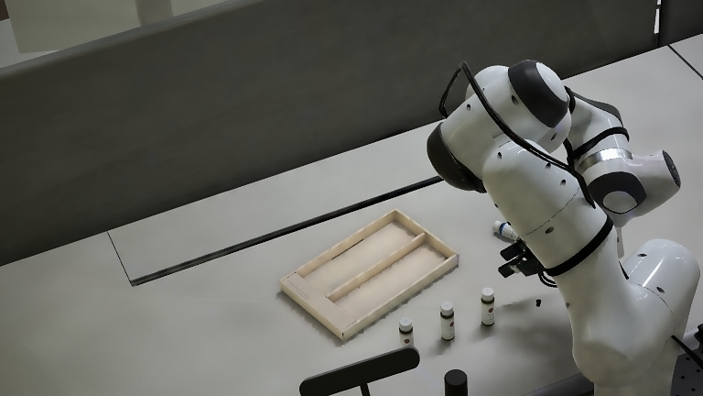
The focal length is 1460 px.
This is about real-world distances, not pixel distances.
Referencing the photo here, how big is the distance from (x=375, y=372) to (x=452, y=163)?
309 mm

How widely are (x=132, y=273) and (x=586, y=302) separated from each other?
1.093 metres

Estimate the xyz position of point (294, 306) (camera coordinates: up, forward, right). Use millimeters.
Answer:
(-199, 2684, -105)

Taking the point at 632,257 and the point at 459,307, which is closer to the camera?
the point at 632,257

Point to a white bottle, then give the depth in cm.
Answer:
(450, 335), 258.3 cm

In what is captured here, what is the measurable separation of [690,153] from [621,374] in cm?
107.6

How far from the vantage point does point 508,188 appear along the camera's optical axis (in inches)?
77.08

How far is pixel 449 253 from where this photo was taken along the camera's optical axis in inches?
107.60

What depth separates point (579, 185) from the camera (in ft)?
6.447

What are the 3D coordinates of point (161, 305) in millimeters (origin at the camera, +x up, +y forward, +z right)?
(-199, 2711, -352)

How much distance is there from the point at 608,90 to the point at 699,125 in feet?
0.702

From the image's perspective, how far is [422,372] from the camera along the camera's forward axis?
2542 millimetres

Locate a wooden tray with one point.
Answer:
[411, 260]

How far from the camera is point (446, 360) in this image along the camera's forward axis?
8.395 feet

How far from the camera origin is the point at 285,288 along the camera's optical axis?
2.696 metres

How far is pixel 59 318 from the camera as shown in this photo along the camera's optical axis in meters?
2.706

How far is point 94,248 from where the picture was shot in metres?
2.840

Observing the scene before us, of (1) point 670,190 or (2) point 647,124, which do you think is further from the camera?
(2) point 647,124

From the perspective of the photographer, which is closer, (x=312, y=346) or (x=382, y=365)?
(x=382, y=365)
